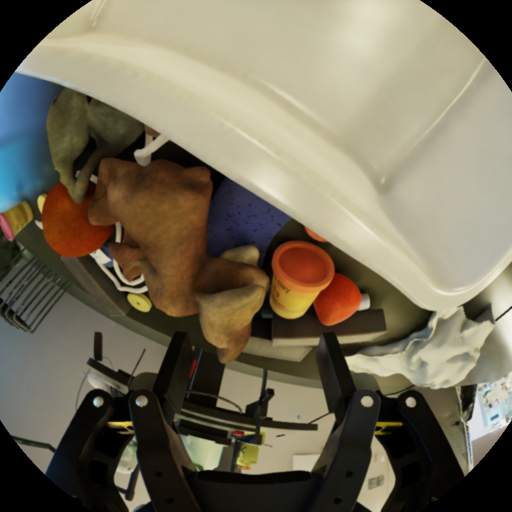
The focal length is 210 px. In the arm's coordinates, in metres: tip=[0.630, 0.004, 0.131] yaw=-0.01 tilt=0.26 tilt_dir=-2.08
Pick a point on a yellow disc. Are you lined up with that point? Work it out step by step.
Yellow disc: pixel (139, 303)
Where the gripper would land: (267, 247)
Error right in the image ≈ -0.185 m
Error up in the image ≈ -0.118 m
Image right, in the arm's axes = (cos(yaw), sin(yaw)) = (cos(-0.01), sin(-0.01)) = (1.000, -0.010)
Image up, in the arm's axes = (-sin(yaw), cos(yaw)) = (0.010, 1.000)
Move = error right × image right + error up × image up = -0.185 × (1.000, -0.010) + (-0.118) × (0.010, 1.000) = (-0.186, -0.116) m
Target = tip + move = (0.630, 0.004) + (-0.186, -0.116) = (0.444, -0.112) m
Distance to move = √((-0.186)² + (-0.116)²) = 0.219 m
Lined up (within 0.02 m)? 0.219 ≥ 0.02, so no
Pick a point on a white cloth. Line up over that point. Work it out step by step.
White cloth: pixel (435, 358)
Where the gripper would land: (267, 247)
Error right in the image ≈ 0.259 m
Error up in the image ≈ -0.141 m
Image right, in the arm's axes = (cos(yaw), sin(yaw)) = (cos(-0.01), sin(-0.01)) = (1.000, -0.010)
Image up, in the arm's axes = (-sin(yaw), cos(yaw)) = (0.010, 1.000)
Move = error right × image right + error up × image up = 0.259 × (1.000, -0.010) + (-0.141) × (0.010, 1.000) = (0.258, -0.144) m
Target = tip + move = (0.630, 0.004) + (0.258, -0.144) = (0.888, -0.140) m
Distance to move = √(0.258² + (-0.144)²) = 0.295 m
Lined up before moving (within 0.02 m)? 0.295 ≥ 0.02, so no
